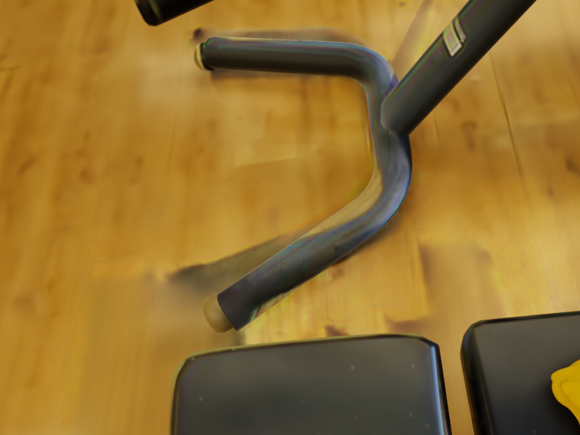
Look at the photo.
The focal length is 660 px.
Work out how far the spot at pixel x=422, y=367 is from the camera's viewpoint. (Unit: m)
0.51
Taking 0.48 metres as the threshold, is the spot at pixel x=505, y=303 beyond it from the camera?
yes
Estimate the camera's range to the spot at pixel x=294, y=228. (Unit: m)
1.18
How far apart, point to point, are the spot at pixel x=422, y=367 and the spot at pixel x=127, y=6 in m?
1.42
Give me the depth of the spot at pixel x=124, y=148. (Unit: m)
1.38
Is the spot at pixel x=435, y=136 out past 0.58 metres from the camera?
yes
